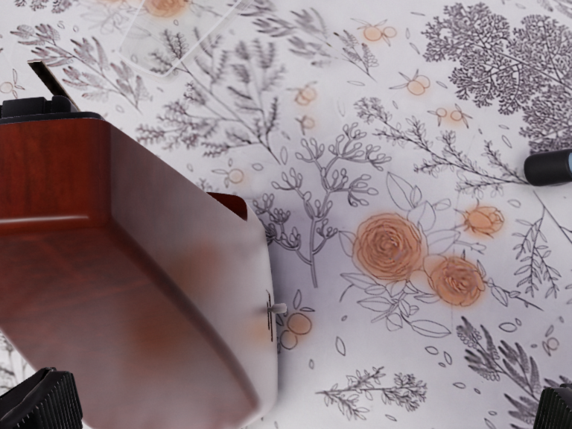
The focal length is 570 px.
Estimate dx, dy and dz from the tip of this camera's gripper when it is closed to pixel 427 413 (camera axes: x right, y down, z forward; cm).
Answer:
(6.7, 6.6, 18.7)

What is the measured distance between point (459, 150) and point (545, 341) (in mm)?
115

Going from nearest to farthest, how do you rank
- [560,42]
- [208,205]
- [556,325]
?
1. [208,205]
2. [556,325]
3. [560,42]

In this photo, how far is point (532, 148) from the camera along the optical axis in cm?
33.3

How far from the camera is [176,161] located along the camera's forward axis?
1.104ft

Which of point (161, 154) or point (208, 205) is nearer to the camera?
point (208, 205)

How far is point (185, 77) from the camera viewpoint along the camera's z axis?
35.7cm

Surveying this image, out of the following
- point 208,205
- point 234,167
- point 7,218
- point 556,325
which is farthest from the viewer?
point 234,167

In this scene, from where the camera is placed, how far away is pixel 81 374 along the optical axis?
0.189 m

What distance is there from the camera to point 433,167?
33.1 cm

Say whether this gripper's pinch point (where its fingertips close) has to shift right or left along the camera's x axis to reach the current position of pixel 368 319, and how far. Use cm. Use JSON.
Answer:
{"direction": "right", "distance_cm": 4.0}

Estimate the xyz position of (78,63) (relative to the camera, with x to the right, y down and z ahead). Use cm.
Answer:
(-13.2, -9.6, 36.2)

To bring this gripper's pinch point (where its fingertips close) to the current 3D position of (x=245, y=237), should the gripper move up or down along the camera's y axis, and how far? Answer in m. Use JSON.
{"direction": "up", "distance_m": 0.024}

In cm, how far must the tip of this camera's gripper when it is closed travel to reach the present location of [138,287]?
6.2

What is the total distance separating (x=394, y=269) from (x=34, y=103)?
0.734 feet

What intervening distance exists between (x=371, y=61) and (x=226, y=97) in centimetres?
9.4

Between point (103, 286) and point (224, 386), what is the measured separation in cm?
9.2

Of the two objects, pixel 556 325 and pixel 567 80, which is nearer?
pixel 556 325

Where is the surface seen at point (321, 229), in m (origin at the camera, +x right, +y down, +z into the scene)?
(0.020, 0.008, 0.320)

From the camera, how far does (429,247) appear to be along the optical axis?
31.4 centimetres

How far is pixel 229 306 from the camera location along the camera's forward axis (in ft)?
0.648

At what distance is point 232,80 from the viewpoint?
13.98 inches

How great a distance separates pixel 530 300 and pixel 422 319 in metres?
0.059

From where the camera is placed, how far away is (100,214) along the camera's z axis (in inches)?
4.57

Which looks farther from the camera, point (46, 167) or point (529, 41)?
point (529, 41)

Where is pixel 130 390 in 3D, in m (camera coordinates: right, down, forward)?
(-0.057, 0.065, 0.209)

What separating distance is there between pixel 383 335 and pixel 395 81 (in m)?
0.156
